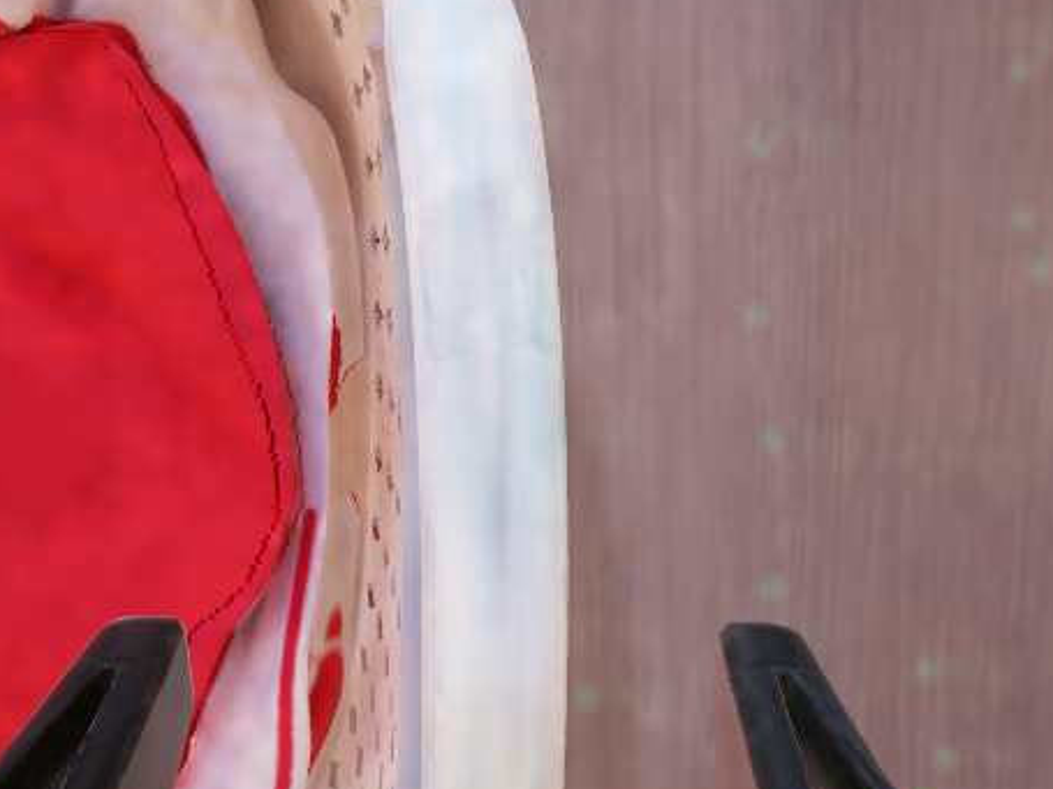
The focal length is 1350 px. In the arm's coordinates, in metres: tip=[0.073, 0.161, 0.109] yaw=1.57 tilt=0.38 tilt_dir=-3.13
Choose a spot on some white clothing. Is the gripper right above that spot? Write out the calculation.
White clothing: at (234, 769)
Where the gripper would land: (486, 366)
Offset right in the image ≈ -0.036 m
Offset up in the image ≈ -0.054 m
Image right, in the arm's axes = (cos(yaw), sin(yaw)) = (cos(1.57), sin(1.57)) = (0.001, 1.000)
Image up, in the arm's axes = (-sin(yaw), cos(yaw)) = (-1.000, 0.001)
Move = offset right · image right + offset up · image up = -0.036 · (0.001, 1.000) + (-0.054) · (-1.000, 0.001) = (0.054, -0.036) m
Goal = tip + move = (0.073, 0.161) + (0.054, -0.036) = (0.127, 0.125) m
Distance to move = √(0.054² + (-0.036)²) = 0.065 m
Lined up (within 0.02 m)? 0.065 ≥ 0.02, so no
